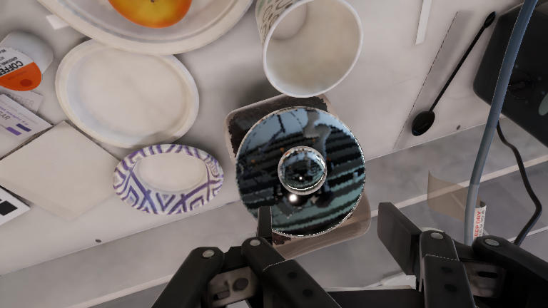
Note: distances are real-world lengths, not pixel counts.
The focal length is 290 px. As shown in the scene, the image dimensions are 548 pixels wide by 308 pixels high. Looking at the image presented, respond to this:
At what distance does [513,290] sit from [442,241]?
3.0 centimetres

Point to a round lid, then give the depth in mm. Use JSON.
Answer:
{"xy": [298, 191], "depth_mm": 248}

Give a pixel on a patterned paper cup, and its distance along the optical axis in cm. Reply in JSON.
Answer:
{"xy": [305, 57], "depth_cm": 30.7}

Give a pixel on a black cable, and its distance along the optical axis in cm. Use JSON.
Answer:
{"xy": [527, 187], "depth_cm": 38.8}

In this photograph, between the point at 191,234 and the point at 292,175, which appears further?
the point at 191,234

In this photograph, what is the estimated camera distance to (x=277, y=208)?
0.268 meters

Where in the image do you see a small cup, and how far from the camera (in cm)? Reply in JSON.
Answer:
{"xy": [33, 56], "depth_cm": 26.1}

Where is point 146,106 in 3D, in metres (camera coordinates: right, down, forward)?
(-0.160, -0.060, 0.358)

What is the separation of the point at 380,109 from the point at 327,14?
0.227m

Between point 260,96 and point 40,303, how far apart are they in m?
0.482

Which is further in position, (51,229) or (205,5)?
(51,229)

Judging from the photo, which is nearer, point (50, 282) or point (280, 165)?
point (280, 165)

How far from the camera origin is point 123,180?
0.389m

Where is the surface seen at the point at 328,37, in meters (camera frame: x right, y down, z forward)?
(0.055, -0.118, 0.289)

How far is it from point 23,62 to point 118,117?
0.114 meters

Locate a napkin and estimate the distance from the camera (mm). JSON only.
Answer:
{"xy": [40, 175], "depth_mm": 382}

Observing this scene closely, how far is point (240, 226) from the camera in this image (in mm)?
491

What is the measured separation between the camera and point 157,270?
1.512ft

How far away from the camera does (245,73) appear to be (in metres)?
0.362

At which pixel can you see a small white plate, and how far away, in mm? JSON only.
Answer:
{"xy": [150, 111], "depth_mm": 364}

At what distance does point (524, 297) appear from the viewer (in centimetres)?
10.4

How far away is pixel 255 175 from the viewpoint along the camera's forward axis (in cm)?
27.1

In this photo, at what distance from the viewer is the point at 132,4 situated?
0.236 metres
